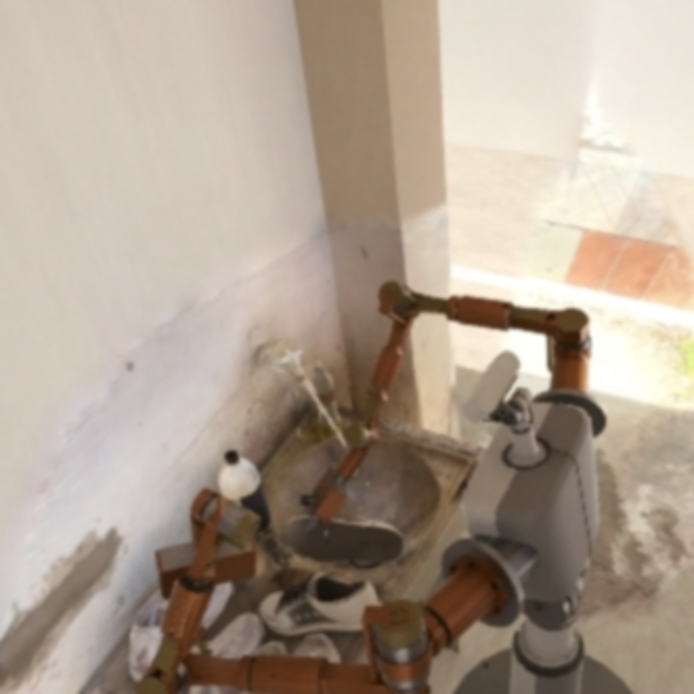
**Question:** Has the white sneaker located at x=298, y=615 got more than 1 metre of space between it and the camera?
(A) No
(B) Yes
**Answer:** B

**Question:** Estimate the camera's range to the point at x=506, y=615.
(A) 2.12 metres
(B) 1.31 metres
**Answer:** B

**Question:** Can you tell how far the point at x=479, y=560 is from the camera?
(A) 2.07 metres
(B) 5.21 metres
(C) 3.28 metres
(D) 1.30 metres
**Answer:** D

**Question:** Could you figure out which of the point at x=388, y=464 and the point at x=541, y=468 is farther away?
(A) the point at x=541, y=468
(B) the point at x=388, y=464
**Answer:** B

**Question:** Let me know the depth of the point at x=271, y=516.
(A) 1.36 metres
(B) 2.03 metres
**Answer:** B

